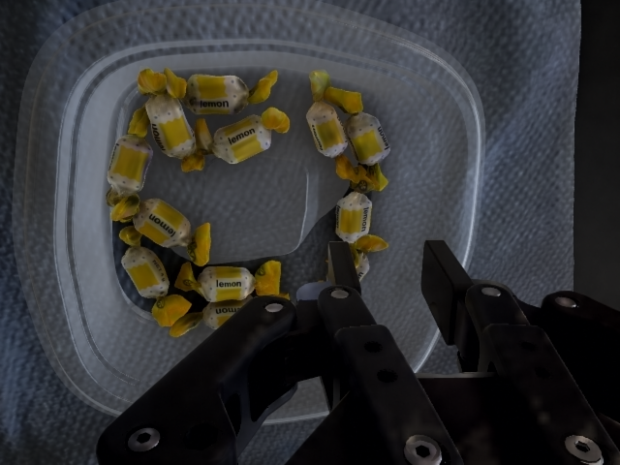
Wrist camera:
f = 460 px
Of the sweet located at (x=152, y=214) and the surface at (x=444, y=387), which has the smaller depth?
the surface at (x=444, y=387)
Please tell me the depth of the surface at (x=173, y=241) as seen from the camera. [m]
0.209 metres
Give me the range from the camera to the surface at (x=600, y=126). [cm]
25.6 centimetres
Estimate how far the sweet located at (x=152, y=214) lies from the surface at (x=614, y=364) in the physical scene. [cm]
17.5 centimetres
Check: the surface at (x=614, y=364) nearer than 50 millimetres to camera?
no
